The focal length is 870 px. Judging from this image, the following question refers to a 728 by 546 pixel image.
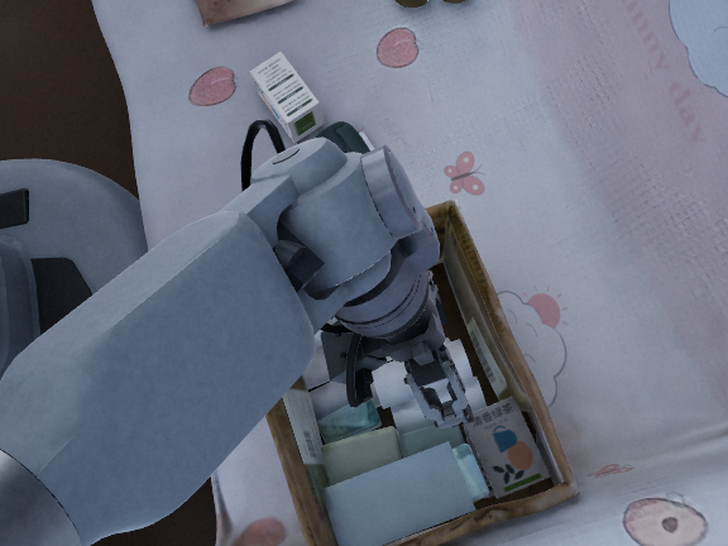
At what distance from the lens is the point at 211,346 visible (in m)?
0.43

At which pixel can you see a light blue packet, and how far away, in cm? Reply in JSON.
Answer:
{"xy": [474, 484], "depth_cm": 84.3}

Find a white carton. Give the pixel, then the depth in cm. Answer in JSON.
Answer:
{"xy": [521, 467], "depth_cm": 87.3}

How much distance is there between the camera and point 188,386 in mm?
414

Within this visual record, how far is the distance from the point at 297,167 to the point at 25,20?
4.674ft

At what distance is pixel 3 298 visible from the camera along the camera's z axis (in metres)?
1.20

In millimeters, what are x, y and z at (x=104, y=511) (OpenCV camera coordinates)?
(-115, 105, 380)

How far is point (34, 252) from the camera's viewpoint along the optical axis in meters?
1.29

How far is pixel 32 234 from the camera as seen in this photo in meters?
1.30

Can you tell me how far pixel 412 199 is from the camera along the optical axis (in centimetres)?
52.9

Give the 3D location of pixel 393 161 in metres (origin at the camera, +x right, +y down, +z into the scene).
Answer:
(0.018, -0.068, 0.526)

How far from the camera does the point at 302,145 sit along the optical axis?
536 millimetres

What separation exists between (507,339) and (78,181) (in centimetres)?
79.4

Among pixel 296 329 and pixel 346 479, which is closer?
pixel 296 329

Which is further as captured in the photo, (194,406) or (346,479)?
(346,479)

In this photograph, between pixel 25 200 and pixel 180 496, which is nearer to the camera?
pixel 180 496

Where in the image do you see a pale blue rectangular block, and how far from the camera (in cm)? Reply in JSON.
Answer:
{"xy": [381, 503], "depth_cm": 85.3}

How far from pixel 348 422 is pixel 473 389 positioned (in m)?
0.14

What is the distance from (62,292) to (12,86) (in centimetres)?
61.7

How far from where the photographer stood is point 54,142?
1.63m
